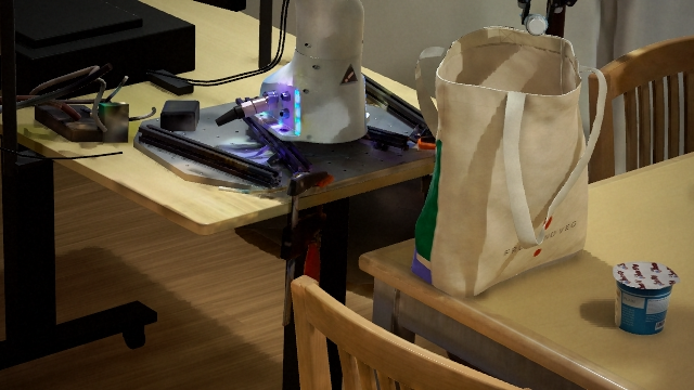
lens-to-white canvas tote bag at [485, 139] distance: 10 feet
the spot at [438, 235] vs the spot at [234, 101] farther: The spot at [234, 101]
the spot at [542, 261] distance to camera: 11 feet
the spot at [107, 145] to the spot at [408, 360] straight line: 3 feet
range to the spot at [107, 145]: 12 feet
the spot at [438, 235] ↔ the spot at [234, 101] distance: 2 feet
